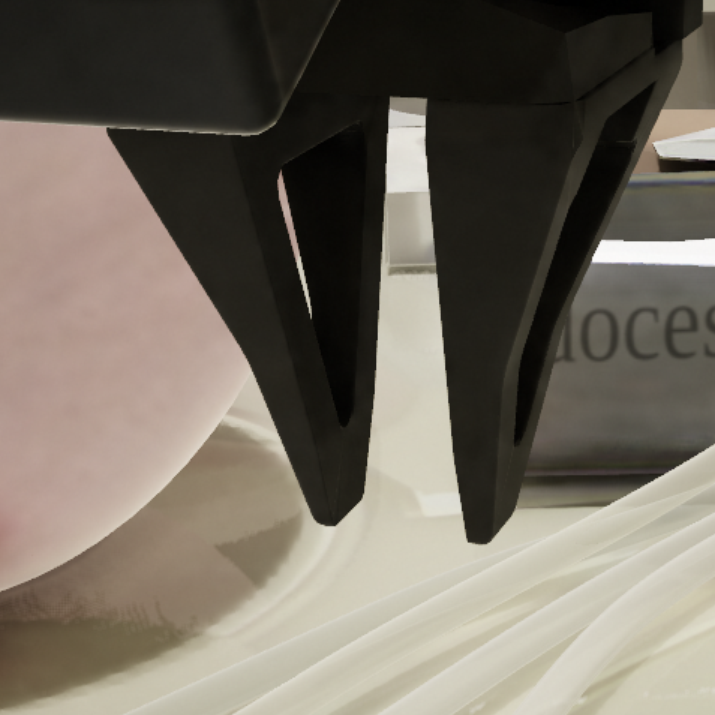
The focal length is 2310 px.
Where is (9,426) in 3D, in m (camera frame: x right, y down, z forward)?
(-0.066, 0.013, 0.436)

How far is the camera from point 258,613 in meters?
0.469

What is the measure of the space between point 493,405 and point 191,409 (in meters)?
0.149

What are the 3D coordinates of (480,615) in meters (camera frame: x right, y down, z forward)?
(0.025, 0.052, 0.465)

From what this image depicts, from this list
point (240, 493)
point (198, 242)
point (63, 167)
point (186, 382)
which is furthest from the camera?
point (240, 493)

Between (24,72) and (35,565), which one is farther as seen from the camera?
(35,565)

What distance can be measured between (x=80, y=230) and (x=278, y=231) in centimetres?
10.9

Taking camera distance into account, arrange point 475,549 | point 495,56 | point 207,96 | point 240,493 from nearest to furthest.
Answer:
point 207,96 < point 495,56 < point 475,549 < point 240,493

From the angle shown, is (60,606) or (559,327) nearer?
(559,327)

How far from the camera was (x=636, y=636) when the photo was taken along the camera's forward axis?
453mm

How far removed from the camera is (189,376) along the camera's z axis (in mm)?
463

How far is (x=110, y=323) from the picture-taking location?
0.440 meters

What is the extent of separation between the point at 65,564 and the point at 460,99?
225 millimetres

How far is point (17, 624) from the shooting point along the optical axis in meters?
0.469

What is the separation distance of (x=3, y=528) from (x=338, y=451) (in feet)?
0.377

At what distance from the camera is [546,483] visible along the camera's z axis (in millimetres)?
534

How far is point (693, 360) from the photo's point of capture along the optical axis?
52.4 centimetres

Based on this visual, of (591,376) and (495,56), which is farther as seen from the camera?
(591,376)

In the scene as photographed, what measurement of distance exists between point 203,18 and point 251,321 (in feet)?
0.361

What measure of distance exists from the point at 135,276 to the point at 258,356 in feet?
0.352

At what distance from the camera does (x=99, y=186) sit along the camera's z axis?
1.427ft

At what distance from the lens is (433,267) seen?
28.10 inches

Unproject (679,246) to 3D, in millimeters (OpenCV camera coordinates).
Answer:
(72, -25, 516)
